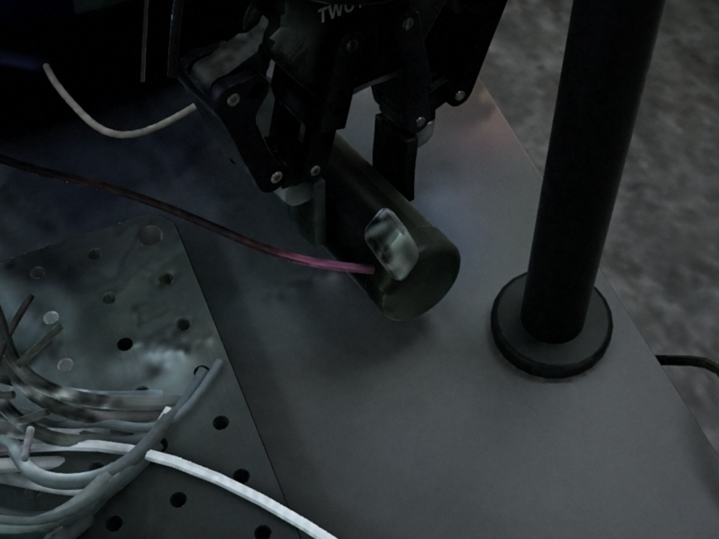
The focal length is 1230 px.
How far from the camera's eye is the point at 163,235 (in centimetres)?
54.3

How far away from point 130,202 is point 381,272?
0.495 feet

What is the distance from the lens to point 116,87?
0.602 m

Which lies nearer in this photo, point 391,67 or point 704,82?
point 391,67

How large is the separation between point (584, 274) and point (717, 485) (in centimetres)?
10.0

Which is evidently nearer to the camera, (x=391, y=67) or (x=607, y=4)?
(x=607, y=4)

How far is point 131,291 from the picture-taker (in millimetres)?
526

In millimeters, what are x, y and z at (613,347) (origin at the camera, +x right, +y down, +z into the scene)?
(108, 33, 521)

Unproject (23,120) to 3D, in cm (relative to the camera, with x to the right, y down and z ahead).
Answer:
(-16.3, -7.2, 59.4)

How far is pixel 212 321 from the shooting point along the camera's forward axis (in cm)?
51.6

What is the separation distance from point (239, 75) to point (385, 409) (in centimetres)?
15.8

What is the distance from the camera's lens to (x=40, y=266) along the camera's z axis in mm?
535

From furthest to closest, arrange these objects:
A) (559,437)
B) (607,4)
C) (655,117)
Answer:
1. (655,117)
2. (559,437)
3. (607,4)

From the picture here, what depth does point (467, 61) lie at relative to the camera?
1.610ft

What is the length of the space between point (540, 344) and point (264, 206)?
147 millimetres

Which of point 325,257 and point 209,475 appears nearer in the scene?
point 209,475

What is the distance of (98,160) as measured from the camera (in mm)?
591

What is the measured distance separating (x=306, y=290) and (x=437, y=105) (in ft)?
0.335

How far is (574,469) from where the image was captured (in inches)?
19.26

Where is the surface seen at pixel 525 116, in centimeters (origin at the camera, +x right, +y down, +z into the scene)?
(25.8, -23.8, 190.6)

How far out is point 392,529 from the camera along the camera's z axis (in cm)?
47.7

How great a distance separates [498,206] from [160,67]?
0.591 feet

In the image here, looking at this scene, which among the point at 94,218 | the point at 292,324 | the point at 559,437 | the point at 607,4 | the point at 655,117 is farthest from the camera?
the point at 655,117
